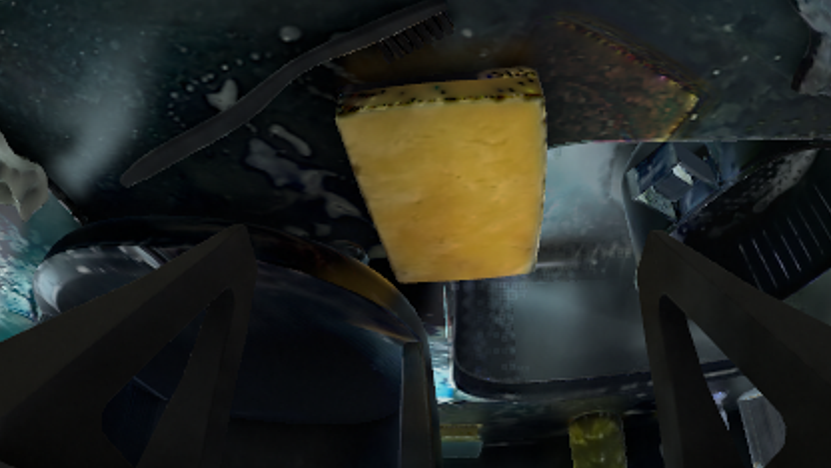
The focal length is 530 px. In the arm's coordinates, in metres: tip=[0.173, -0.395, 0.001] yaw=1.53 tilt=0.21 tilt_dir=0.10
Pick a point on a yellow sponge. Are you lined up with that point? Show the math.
Yellow sponge: pixel (404, 145)
Going straight down, the gripper lands at: (441, 37)
Offset right in the image: about -0.014 m
Offset up in the image: about -0.039 m
Image right, in the arm's axes = (cos(yaw), sin(yaw)) = (cos(1.53), sin(1.53)) = (0.041, 0.999)
Image up, in the arm's axes = (-sin(yaw), cos(yaw)) = (-0.999, 0.041)
Move = offset right * image right + offset up * image up = -0.014 * (0.041, 0.999) + (-0.039) * (-0.999, 0.041) = (0.038, -0.016) m
Target = tip + move = (0.173, -0.395) + (0.038, -0.016) = (0.211, -0.411) m
Length of the move = sqrt(0.038^2 + (-0.016)^2) = 0.041 m
Lined up (within 0.02 m)? 0.041 >= 0.02, so no
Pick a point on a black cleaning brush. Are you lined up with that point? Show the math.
Black cleaning brush: pixel (430, 25)
Going straight down, the gripper lands at: (441, 37)
Offset right in the image: about -0.004 m
Offset up in the image: about 0.005 m
Image right, in the arm's axes = (cos(yaw), sin(yaw)) = (cos(1.53), sin(1.53)) = (0.041, 0.999)
Image up, in the arm's axes = (-sin(yaw), cos(yaw)) = (-0.999, 0.041)
Move = offset right * image right + offset up * image up = -0.004 * (0.041, 0.999) + 0.005 * (-0.999, 0.041) = (-0.005, -0.004) m
Target = tip + move = (0.173, -0.395) + (-0.005, -0.004) = (0.168, -0.399) m
Length of the move = sqrt((-0.005)^2 + (-0.004)^2) = 0.006 m
Lined up (within 0.02 m)? 0.006 < 0.02, so yes
